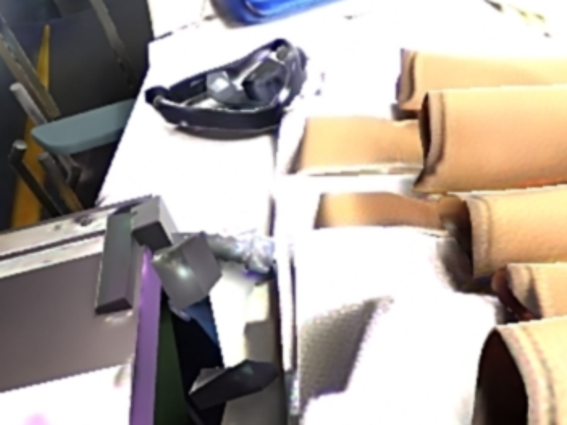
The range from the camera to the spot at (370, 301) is 36.6 centimeters.
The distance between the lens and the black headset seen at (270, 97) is 57.7 centimeters.
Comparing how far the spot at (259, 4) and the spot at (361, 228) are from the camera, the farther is the spot at (259, 4).
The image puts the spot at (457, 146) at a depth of 41.8 centimeters.
